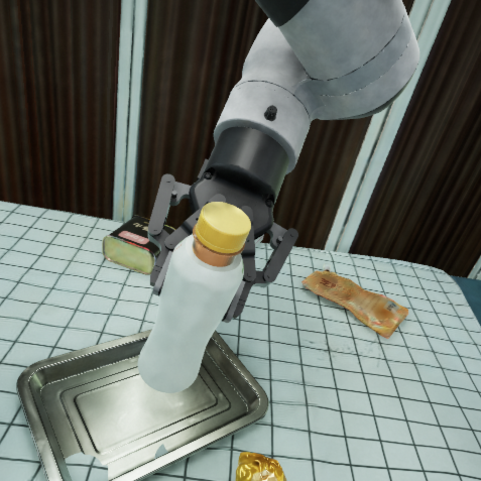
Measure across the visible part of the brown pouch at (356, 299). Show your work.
Physical size ≈ 17.3 cm
Edge pixels: (312, 273), (399, 325)
Size in pixels = sqrt((399 - 312)^2 + (325 - 273)^2) = 101 px
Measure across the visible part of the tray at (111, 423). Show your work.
Physical size ≈ 24.1 cm
Edge pixels: (34, 442), (249, 371)
Size in pixels = sqrt((249 - 34)^2 + (442 - 371)^2) = 226 px
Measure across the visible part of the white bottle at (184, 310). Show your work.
Physical size ≈ 5.5 cm
Edge pixels: (159, 300), (218, 324)
Size in pixels = sqrt((218 - 159)^2 + (324 - 300)^2) = 64 px
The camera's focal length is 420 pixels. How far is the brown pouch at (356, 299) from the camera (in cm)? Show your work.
Distance from the camera = focal length * physical size / size in pixels = 420 * 17.3 / 101 = 71.9 cm
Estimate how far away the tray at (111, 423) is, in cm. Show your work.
Distance from the camera = focal length * physical size / size in pixels = 420 * 24.1 / 226 = 44.8 cm
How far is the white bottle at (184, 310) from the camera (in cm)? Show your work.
Distance from the camera = focal length * physical size / size in pixels = 420 * 5.5 / 64 = 36.1 cm
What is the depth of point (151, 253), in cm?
64.9
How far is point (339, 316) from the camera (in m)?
0.705
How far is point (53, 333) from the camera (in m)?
0.536
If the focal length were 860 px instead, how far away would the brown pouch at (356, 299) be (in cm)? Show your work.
Distance from the camera = focal length * physical size / size in pixels = 860 * 17.3 / 101 = 147.3 cm
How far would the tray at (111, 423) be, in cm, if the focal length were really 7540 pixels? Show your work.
Distance from the camera = focal length * physical size / size in pixels = 7540 * 24.1 / 226 = 804.0 cm
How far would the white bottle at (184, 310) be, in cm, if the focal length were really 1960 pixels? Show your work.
Distance from the camera = focal length * physical size / size in pixels = 1960 * 5.5 / 64 = 168.4 cm
